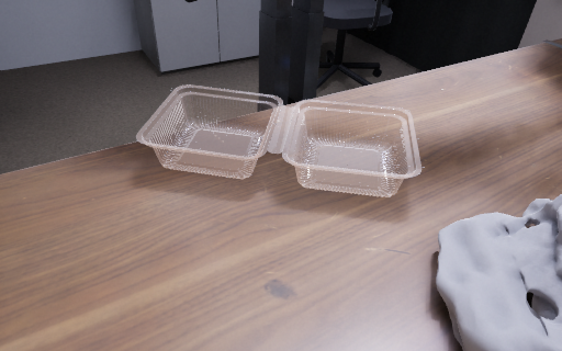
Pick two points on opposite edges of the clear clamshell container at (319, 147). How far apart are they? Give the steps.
Actual size ≈ 28.7 cm
Edges: (143, 125), (419, 155)
Size in pixels = √((419 − 143)² + (155 − 125)²) = 278 px
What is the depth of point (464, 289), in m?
0.299
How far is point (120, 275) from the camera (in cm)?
33.4
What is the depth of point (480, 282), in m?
0.302
